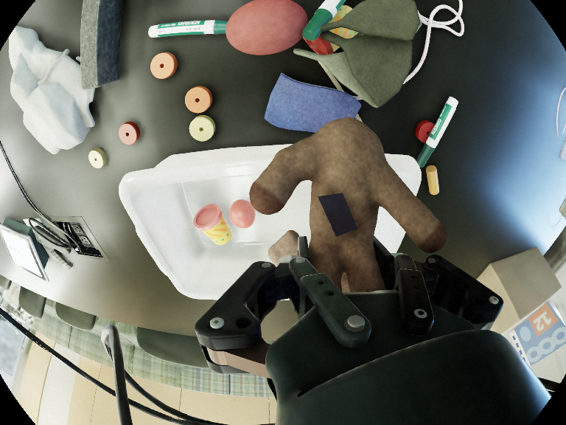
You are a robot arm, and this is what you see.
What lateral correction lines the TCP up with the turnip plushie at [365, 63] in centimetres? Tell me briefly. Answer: Probably 3.6 centimetres to the right.
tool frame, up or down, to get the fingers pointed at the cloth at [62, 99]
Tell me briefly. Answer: It's up.
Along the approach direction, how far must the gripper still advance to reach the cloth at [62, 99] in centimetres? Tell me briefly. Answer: 3.4 centimetres in the pointing direction.
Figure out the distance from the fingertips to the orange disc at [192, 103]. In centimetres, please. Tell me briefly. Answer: About 24.0 centimetres.
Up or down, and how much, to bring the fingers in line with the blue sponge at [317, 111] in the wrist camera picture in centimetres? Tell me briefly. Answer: That's 12.2 centimetres up, gripper frame.
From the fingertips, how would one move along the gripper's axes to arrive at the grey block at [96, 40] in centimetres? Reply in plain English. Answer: 25.6 centimetres to the left, 22.5 centimetres up and 1.6 centimetres forward in the hand's frame.
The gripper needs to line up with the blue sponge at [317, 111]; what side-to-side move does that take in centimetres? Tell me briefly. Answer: Approximately 0.5 centimetres to the left.
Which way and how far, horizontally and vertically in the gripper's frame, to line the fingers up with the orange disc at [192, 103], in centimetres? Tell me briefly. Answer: Move 16.1 centimetres to the left and 13.8 centimetres up.
